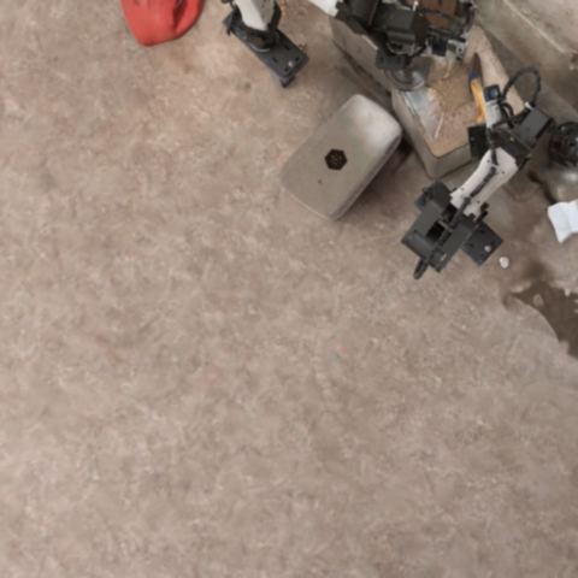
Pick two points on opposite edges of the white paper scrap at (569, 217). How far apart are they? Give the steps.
True size ≈ 8.8 cm
Endpoints: (563, 202), (576, 233)
Size in pixels = √((576 − 563)² + (233 − 202)²) = 34 px
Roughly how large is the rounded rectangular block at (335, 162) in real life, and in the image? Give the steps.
True size ≈ 31.7 cm
Endpoints: (301, 203), (382, 108)
Size in pixels = √((382 − 301)² + (203 − 108)²) = 125 px
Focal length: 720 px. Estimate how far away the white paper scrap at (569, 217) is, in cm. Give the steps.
Depth = focal length × true size ÷ size in pixels = 720 × 8.8 ÷ 34 = 186.4 cm
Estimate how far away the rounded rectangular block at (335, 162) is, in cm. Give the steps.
Depth = focal length × true size ÷ size in pixels = 720 × 31.7 ÷ 125 = 182.6 cm
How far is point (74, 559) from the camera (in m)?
1.895
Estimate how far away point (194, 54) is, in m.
1.958
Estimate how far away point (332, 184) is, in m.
1.820
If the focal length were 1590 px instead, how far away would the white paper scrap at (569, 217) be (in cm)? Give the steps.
Depth = focal length × true size ÷ size in pixels = 1590 × 8.8 ÷ 34 = 411.5 cm
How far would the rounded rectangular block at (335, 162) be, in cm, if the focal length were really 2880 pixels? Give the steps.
Depth = focal length × true size ÷ size in pixels = 2880 × 31.7 ÷ 125 = 730.4 cm
